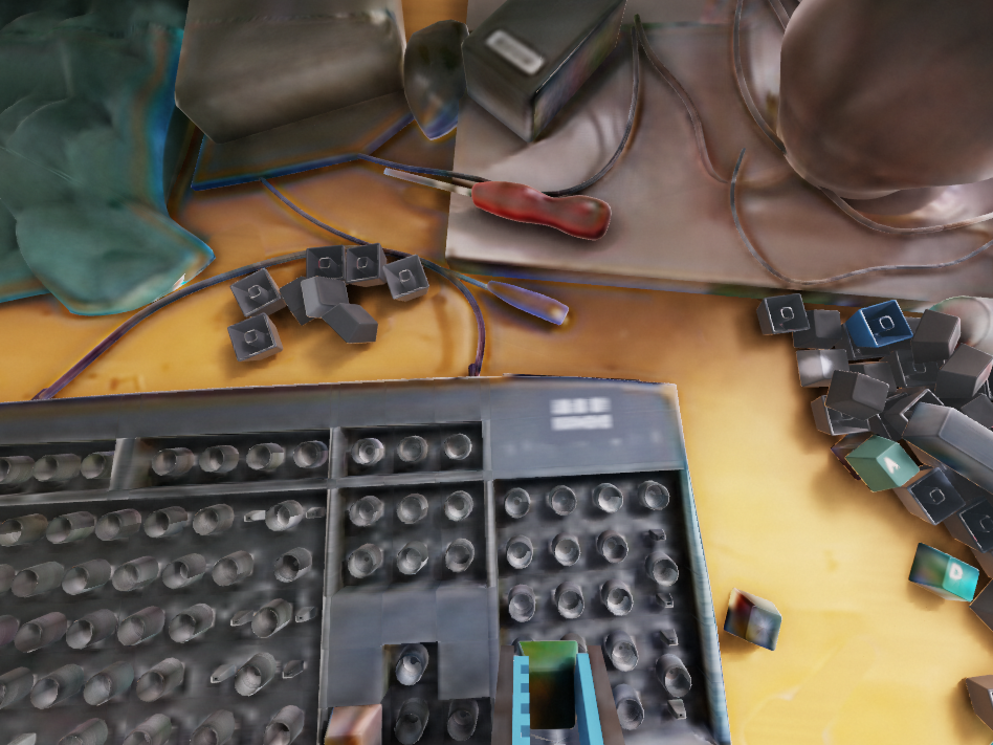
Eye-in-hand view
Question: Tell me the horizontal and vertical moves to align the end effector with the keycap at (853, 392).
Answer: Right 132 millimeters, up 53 millimeters

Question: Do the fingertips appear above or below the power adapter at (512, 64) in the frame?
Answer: Below

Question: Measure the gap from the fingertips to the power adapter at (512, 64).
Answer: About 226 millimeters

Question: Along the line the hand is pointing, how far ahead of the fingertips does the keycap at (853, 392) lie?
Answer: About 73 millimeters

